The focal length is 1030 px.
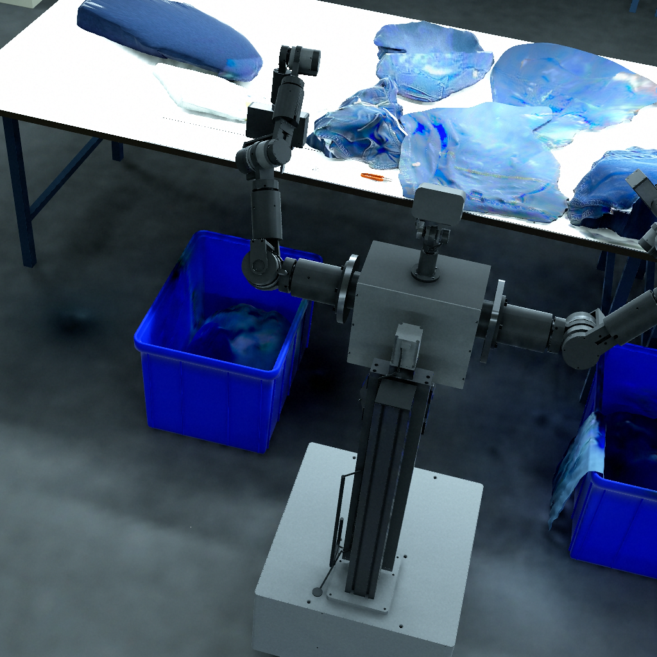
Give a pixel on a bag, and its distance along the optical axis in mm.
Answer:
(187,95), 3555 mm

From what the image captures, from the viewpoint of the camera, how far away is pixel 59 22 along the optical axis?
3971mm

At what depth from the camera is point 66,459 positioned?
344.7 centimetres

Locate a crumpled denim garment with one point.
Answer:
[358, 128]

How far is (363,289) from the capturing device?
234.1 centimetres

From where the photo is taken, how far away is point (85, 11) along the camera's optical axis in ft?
12.81

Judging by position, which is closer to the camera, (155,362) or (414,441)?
(414,441)

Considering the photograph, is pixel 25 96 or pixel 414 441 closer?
pixel 414 441

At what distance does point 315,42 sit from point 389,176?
0.95m

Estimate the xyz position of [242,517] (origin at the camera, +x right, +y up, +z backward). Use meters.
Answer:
(-0.276, -0.608, -3.325)

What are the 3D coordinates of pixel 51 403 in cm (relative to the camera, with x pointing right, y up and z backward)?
(-97.3, -26.3, -363.2)

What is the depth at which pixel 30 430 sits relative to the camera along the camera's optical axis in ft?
11.57

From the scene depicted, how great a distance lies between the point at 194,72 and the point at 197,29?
0.707 feet

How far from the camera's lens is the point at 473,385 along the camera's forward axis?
3.88m

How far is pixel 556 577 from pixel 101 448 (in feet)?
5.09

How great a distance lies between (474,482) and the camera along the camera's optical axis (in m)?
3.09

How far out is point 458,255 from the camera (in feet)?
14.70

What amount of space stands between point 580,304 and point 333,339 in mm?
1081

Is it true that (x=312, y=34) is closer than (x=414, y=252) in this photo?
No
